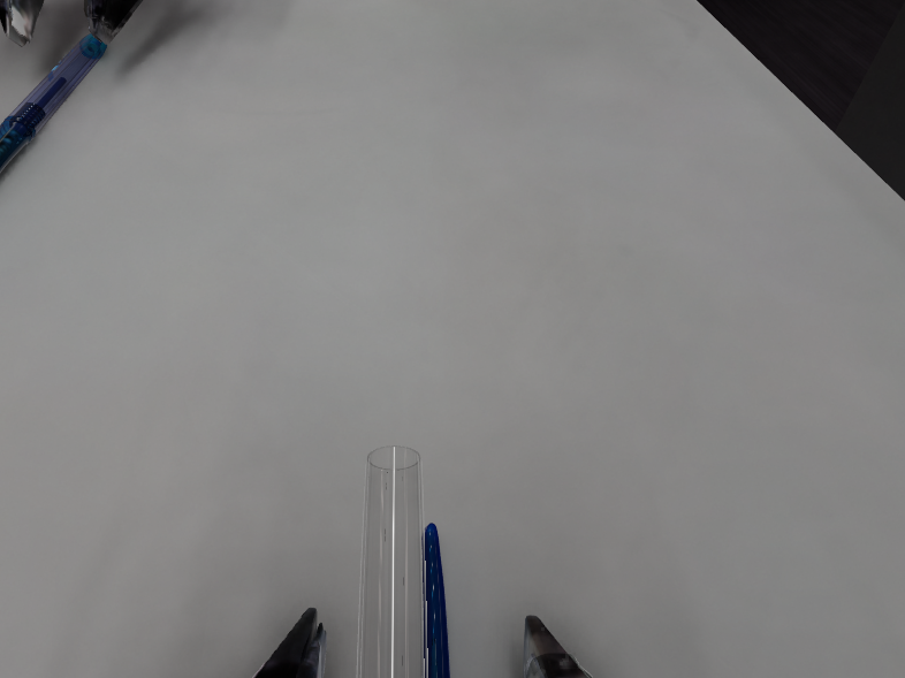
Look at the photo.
forward distance from the jaw tips along the gripper's pointing direction to the blue pen seen at column 81, row 63 (mm): 177
the surface at column 837, row 388 distance along gripper axis (mm): 56
distance from fingertips to the surface at column 75, row 482 (mm): 83
forward gripper travel left to the surface at column 248, row 381 (mm): 56
